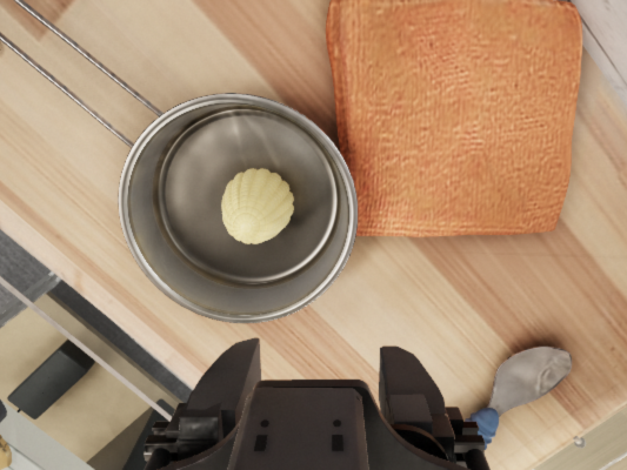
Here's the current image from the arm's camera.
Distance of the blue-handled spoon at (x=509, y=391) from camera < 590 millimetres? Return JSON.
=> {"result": true}
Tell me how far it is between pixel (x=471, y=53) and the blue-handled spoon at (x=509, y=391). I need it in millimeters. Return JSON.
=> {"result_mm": 170}
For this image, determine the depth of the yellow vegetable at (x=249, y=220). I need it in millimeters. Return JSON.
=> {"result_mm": 189}
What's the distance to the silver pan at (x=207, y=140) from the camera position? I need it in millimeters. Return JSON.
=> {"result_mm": 220}
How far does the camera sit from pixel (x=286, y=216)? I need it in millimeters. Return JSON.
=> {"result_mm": 213}
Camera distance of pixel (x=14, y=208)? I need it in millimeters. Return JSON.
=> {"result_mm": 234}
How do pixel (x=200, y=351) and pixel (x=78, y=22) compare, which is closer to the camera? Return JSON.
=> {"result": "pixel (x=78, y=22)"}
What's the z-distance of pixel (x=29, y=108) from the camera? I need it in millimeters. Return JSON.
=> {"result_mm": 220}
